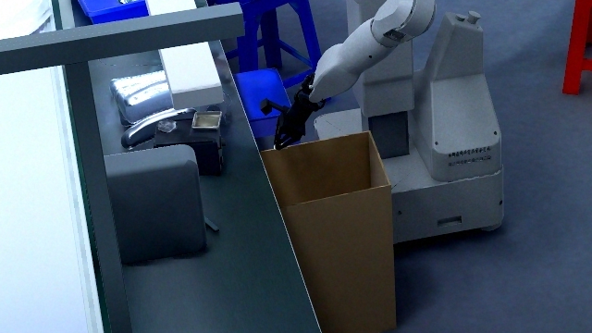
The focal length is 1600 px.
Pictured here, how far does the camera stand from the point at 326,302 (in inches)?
177.09

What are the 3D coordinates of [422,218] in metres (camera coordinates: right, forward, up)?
(0.381, 4.827, -0.158)

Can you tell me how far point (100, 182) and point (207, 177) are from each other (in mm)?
1436

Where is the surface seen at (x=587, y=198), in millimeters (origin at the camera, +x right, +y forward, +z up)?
(925, 5076, -101)

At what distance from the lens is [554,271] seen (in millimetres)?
4777

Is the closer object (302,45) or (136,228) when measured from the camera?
(136,228)

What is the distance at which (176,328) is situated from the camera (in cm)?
350.8

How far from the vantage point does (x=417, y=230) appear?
4.848m

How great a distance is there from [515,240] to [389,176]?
0.448m

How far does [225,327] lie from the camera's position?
3498 mm

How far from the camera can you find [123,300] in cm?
269.8

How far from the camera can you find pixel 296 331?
11.383ft

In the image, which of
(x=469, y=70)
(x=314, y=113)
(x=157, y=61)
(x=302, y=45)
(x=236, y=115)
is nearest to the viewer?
(x=236, y=115)

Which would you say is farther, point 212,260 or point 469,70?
point 469,70

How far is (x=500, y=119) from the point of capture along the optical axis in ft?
18.041

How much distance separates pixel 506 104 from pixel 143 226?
223.3 cm

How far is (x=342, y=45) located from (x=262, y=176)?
1.436ft
